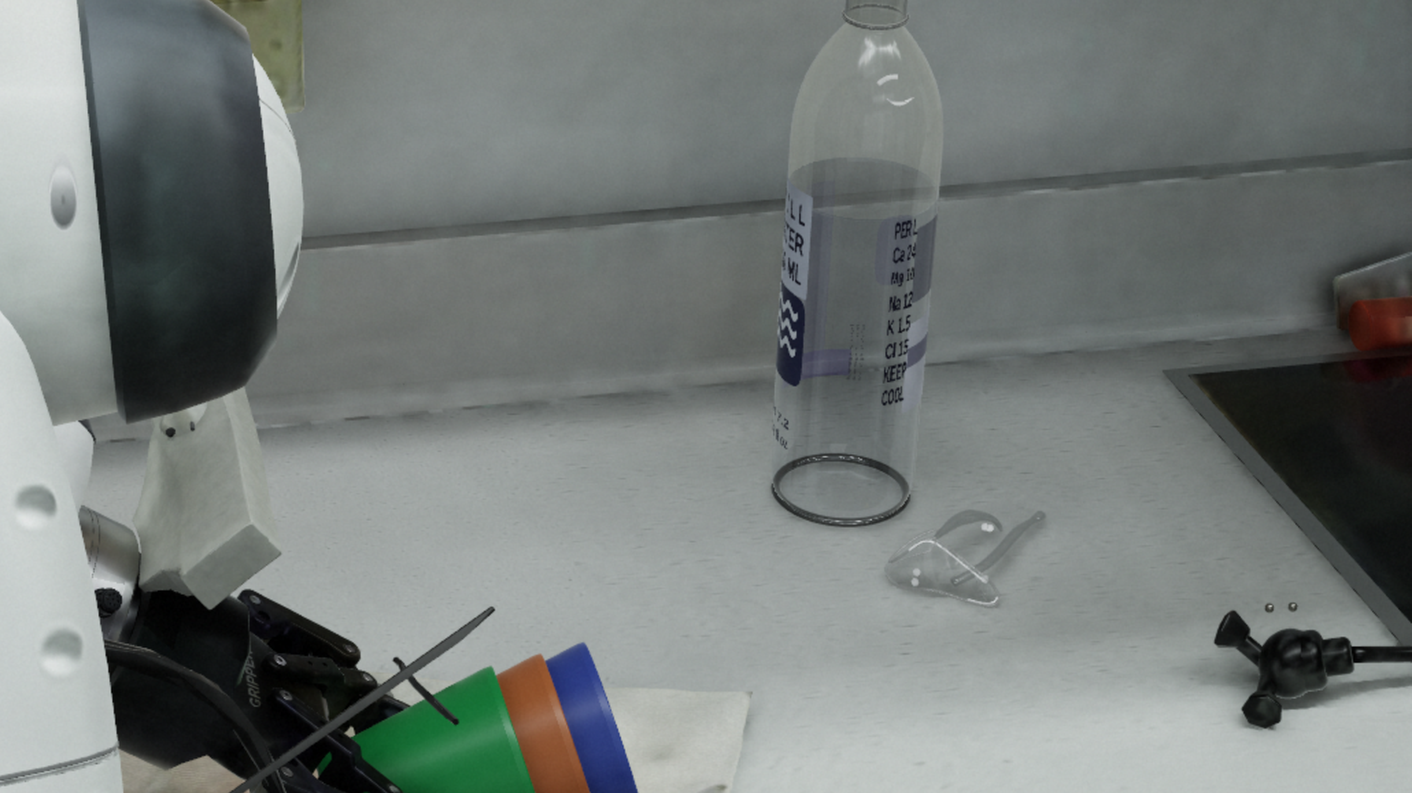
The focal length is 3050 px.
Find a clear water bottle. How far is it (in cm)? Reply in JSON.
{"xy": [847, 215], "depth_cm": 152.1}
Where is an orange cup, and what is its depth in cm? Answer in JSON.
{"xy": [560, 771], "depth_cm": 123.3}
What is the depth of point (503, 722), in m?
1.235
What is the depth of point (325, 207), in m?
1.671
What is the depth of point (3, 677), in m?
0.587
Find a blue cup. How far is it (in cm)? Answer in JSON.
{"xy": [602, 766], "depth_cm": 123.5}
